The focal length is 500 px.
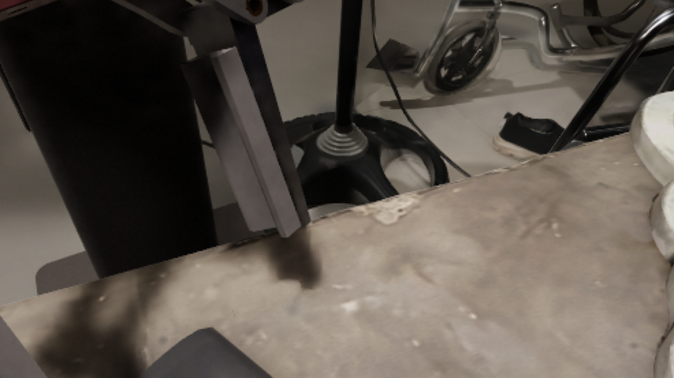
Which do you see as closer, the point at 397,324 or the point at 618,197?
the point at 397,324

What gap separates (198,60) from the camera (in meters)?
0.148

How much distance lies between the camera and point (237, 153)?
161 millimetres

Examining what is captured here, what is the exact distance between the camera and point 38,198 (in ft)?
3.449

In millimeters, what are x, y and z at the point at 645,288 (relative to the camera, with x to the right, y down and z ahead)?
(137, 48, 253)

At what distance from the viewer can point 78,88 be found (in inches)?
16.73

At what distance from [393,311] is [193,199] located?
15.34 inches

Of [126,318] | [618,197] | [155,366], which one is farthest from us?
[618,197]

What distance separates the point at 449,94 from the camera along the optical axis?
1447 mm

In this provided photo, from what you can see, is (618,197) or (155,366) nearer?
(155,366)

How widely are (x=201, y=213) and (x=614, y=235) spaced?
0.431 m

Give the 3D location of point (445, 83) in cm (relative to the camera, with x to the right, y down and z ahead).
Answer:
(26.5, -27.0, 142.7)

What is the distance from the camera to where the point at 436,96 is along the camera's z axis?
56.69 inches

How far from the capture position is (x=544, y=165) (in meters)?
0.321

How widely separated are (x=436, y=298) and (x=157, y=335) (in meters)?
0.130

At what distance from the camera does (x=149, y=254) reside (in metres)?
0.581

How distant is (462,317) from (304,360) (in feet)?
0.245
